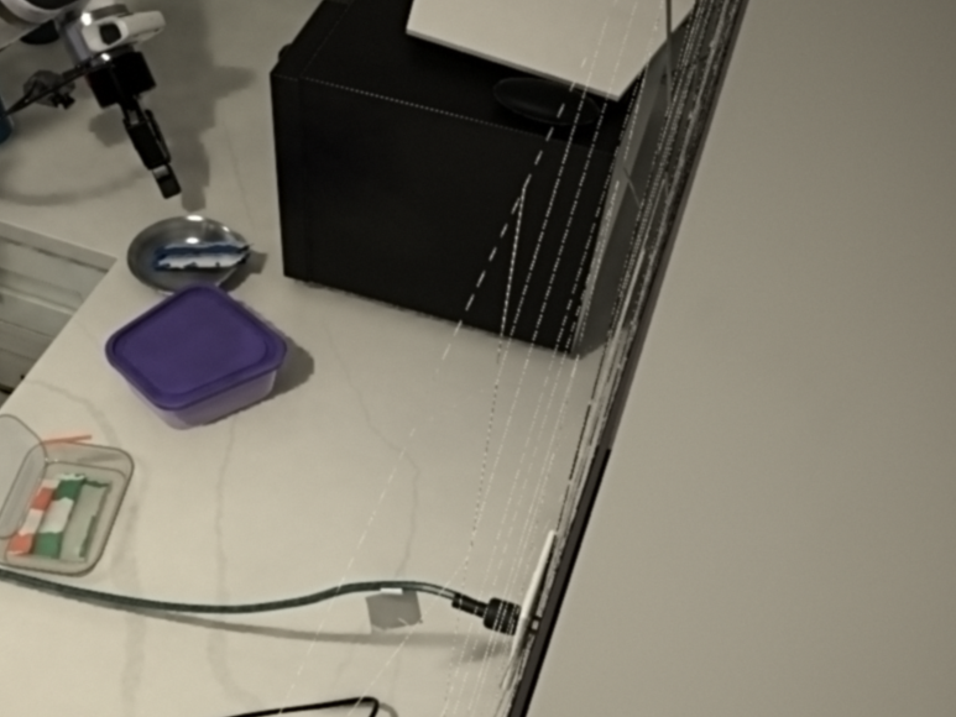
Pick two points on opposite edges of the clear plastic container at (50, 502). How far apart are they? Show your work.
Real span ≈ 13.7 cm
Opposite edges: (12, 568), (61, 437)
Span in the image = √((61 − 12)² + (568 − 437)²) = 140 px
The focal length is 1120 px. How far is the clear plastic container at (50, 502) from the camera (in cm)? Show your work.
Distance = focal length × real span / span in the image = 1120 × 13.7 / 140 = 109.6 cm
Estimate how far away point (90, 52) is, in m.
1.322
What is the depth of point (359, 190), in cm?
122.5
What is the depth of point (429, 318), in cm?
136.9
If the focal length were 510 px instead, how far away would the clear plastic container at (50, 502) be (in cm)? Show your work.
Distance = focal length × real span / span in the image = 510 × 13.7 / 140 = 49.9 cm
